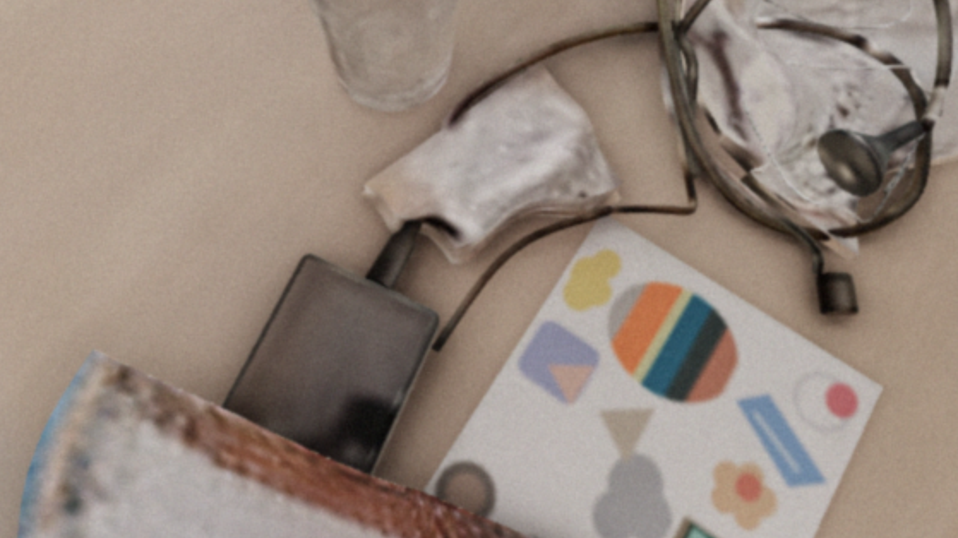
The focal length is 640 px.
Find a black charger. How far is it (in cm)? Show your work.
Pixel: (314, 350)
Endpoints: (279, 296), (424, 362)
Span in pixels = sqrt((424 - 279)^2 + (362 - 296)^2) = 159 px
Physical span: about 7.7 cm
Depth = focal length * physical span / span in pixels = 640 * 7.7 / 159 = 31.0 cm
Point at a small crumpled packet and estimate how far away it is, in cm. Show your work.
Pixel: (497, 165)
Endpoints: (427, 236), (591, 122)
Span in pixels = sqrt((591 - 427)^2 + (236 - 122)^2) = 200 px
Physical span: about 10.6 cm
Depth = focal length * physical span / span in pixels = 640 * 10.6 / 200 = 33.9 cm
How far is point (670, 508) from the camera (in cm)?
29.7
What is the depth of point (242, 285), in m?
0.344
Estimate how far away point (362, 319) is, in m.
0.306
